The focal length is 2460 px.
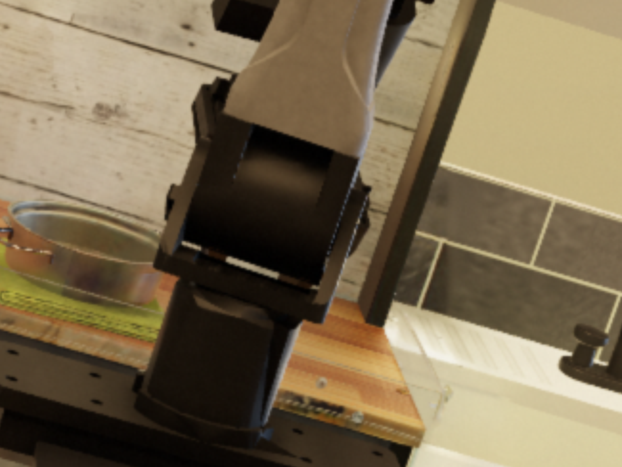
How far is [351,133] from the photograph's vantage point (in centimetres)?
110.0

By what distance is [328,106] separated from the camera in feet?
3.606

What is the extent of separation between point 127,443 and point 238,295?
8.3cm

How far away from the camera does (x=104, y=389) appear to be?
3.714 feet

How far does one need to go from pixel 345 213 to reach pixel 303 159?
0.102ft

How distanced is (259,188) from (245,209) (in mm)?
11

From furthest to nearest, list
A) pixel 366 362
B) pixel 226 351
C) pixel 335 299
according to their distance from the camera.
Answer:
1. pixel 335 299
2. pixel 366 362
3. pixel 226 351

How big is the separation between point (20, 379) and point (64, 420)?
0.095 feet

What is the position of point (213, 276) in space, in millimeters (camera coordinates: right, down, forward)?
(-44, 19, 1105)

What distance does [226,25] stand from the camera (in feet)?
4.744

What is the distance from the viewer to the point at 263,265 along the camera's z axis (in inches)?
44.36

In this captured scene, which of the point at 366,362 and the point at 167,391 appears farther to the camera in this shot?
the point at 366,362

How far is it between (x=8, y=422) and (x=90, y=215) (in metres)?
0.329

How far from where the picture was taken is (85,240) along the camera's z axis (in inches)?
55.65

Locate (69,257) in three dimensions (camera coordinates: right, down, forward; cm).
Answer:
(-13.0, 1.3, 132.5)

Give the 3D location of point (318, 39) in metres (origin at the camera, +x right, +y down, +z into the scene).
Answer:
(0.003, -0.087, 1.095)

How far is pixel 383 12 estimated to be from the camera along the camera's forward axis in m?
1.096

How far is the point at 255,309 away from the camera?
110.5cm

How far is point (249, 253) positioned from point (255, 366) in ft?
0.174

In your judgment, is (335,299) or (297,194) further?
(335,299)

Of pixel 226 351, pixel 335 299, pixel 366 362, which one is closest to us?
pixel 226 351

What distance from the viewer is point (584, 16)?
2209mm

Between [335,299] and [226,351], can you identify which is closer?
[226,351]
